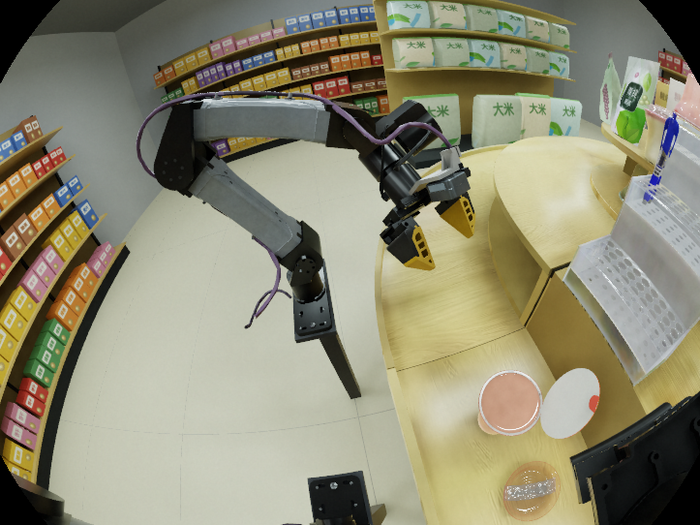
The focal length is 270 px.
- nearer the camera, the pink jelly cup at (x=523, y=406) or the white green snack pouch at (x=619, y=125): The pink jelly cup
- farther target (pixel (x=479, y=210), pixel (x=474, y=324)): Pixel (x=479, y=210)
- z offset pixel (x=521, y=145) from pixel (x=593, y=318): 16 inches
- pixel (x=291, y=269)/pixel (x=583, y=403) farther from lens: Pixel (x=291, y=269)
- pixel (x=302, y=116) camera distance: 12 inches
- Distance (the white green snack pouch at (x=619, y=125), the pink jelly cup at (x=523, y=406)): 23 inches
